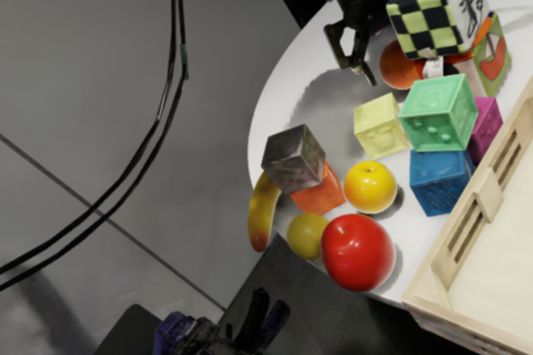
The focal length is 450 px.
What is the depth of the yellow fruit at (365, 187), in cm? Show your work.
Real size ≈ 5.9 cm
Opposite edges: (343, 187), (397, 187)
Apparent size = 397 − 343 = 54 px
Depth = focal length × real size / apparent size = 450 × 5.9 / 54 = 49.2 cm
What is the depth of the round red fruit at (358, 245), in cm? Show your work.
Real size ≈ 7.8 cm
Opposite edges: (358, 213), (358, 291)
Apparent size = 291 − 213 = 78 px
Depth = focal length × real size / apparent size = 450 × 7.8 / 78 = 45.0 cm
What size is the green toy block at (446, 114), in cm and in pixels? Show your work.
Real size ≈ 8.5 cm
Opposite edges: (399, 121), (477, 110)
Apparent size = √((477 − 399)² + (121 − 110)²) = 79 px
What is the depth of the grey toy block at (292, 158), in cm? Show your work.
Real size ≈ 7.5 cm
Opposite edges: (283, 131), (303, 189)
Apparent size = √((303 − 283)² + (189 − 131)²) = 61 px
Depth = focal length × real size / apparent size = 450 × 7.5 / 61 = 55.3 cm
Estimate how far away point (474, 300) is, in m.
0.402
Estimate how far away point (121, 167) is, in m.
1.306
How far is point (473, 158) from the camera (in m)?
0.495
